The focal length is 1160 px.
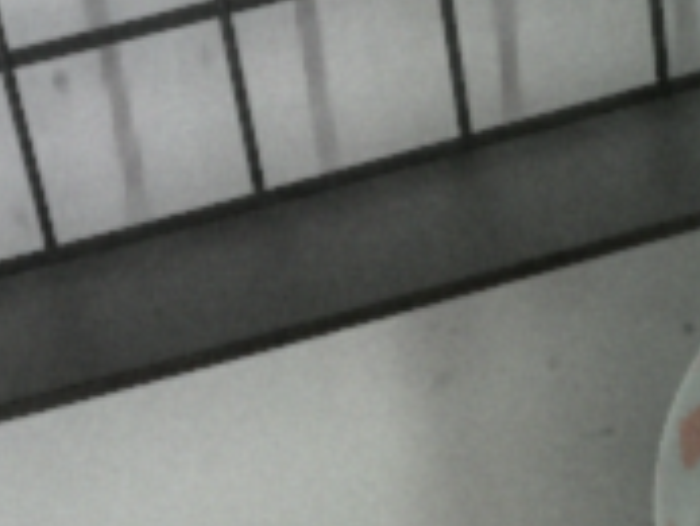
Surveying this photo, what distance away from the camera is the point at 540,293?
243 millimetres

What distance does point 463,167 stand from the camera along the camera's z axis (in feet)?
0.627

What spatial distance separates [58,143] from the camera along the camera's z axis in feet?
0.660

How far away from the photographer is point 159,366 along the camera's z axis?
0.457 feet

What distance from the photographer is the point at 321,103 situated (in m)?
0.216

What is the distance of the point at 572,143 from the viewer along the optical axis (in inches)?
7.63
